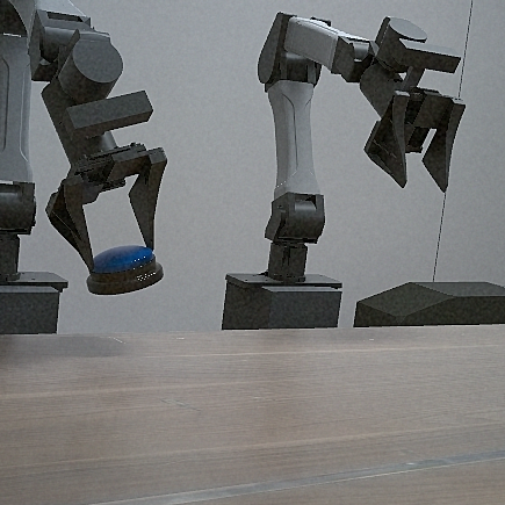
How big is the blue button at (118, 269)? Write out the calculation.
Real span ~ 8.2 cm
Edges: (88, 276), (158, 262)
Apparent span = sqrt((158 - 88)**2 + (276 - 262)**2) = 71 px
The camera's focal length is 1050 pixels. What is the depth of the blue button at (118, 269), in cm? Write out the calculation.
Distance = focal length * real span / apparent span = 1050 * 8.2 / 71 = 121.3 cm
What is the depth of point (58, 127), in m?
1.174
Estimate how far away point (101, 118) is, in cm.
109.1
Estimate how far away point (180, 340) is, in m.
1.275
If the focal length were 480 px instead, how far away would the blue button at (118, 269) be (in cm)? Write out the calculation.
Distance = focal length * real span / apparent span = 480 * 8.2 / 71 = 55.4 cm
